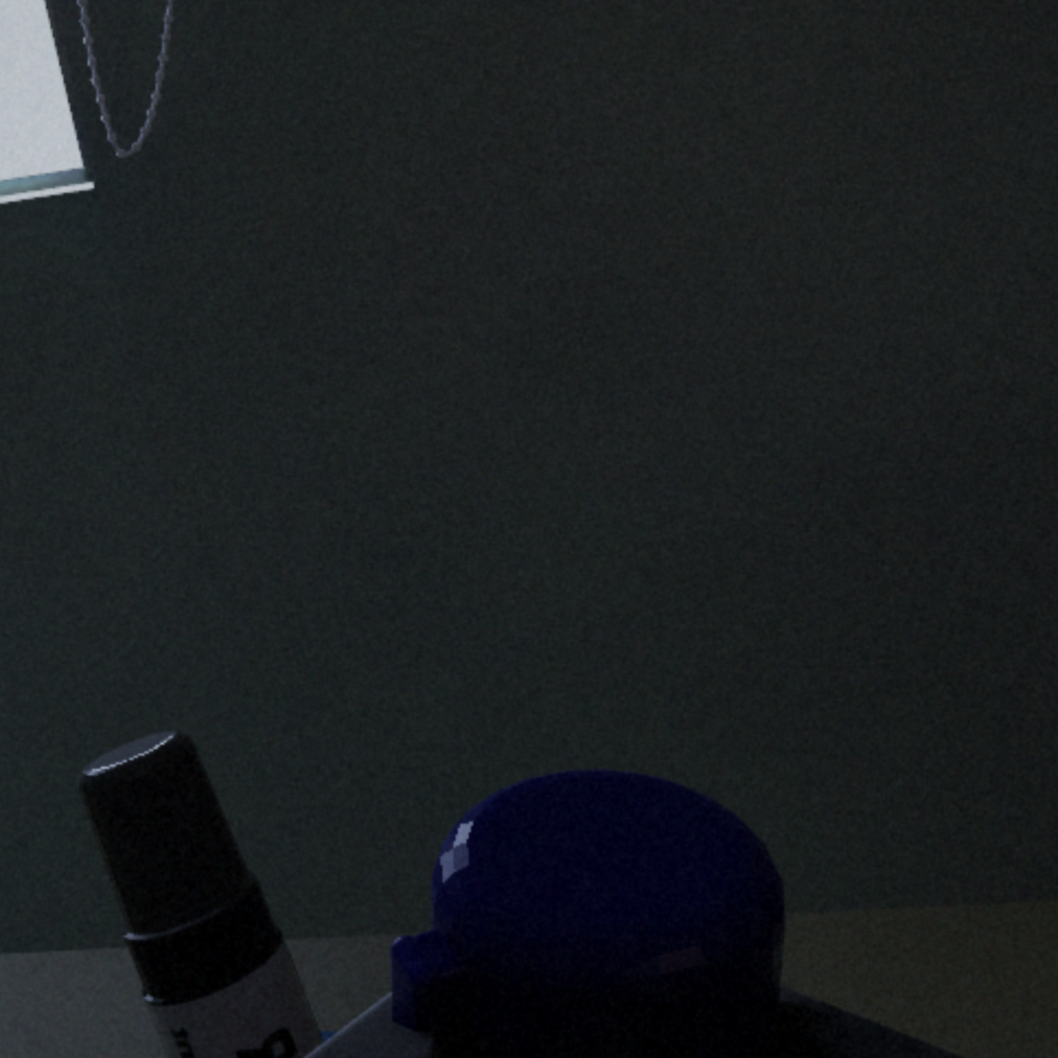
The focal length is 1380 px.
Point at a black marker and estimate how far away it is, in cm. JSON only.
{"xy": [217, 1041], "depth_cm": 14.3}
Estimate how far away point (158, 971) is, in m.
0.14
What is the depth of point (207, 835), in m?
0.14
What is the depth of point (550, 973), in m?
0.07
